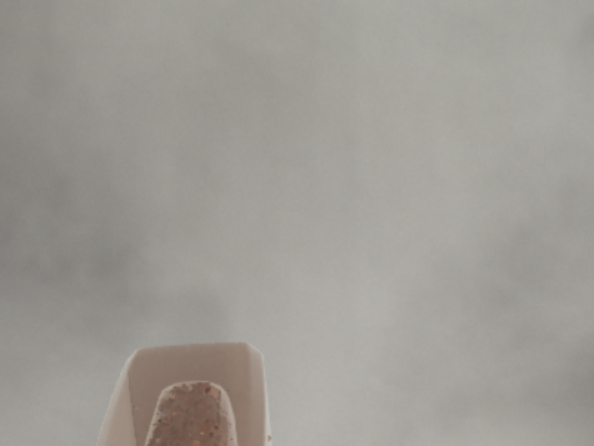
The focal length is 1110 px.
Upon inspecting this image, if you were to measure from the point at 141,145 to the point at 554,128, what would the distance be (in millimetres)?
61

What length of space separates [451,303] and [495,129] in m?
0.03

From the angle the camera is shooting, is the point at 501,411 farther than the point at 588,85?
Yes

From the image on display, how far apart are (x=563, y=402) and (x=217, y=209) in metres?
0.07

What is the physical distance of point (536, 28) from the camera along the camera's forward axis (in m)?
0.16

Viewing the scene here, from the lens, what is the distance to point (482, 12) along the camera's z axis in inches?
6.18

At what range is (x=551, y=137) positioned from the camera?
16.5 cm

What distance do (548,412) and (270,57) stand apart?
0.253ft

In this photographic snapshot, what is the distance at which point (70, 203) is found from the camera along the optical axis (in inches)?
6.65

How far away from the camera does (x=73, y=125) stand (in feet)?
0.54

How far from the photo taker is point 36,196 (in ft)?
0.55

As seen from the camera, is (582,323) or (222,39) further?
(582,323)

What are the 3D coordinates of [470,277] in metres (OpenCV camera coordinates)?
(0.027, 0.009, 0.175)

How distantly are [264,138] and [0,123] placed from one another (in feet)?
0.13

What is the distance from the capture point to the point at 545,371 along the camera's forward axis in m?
0.18

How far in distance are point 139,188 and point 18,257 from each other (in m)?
0.02

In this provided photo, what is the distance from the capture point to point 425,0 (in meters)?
0.16

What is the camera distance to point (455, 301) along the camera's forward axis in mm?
177

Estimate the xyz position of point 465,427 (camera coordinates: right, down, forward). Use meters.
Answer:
(0.029, 0.035, 0.187)

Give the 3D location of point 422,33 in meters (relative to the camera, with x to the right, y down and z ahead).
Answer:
(0.018, -0.027, 0.158)
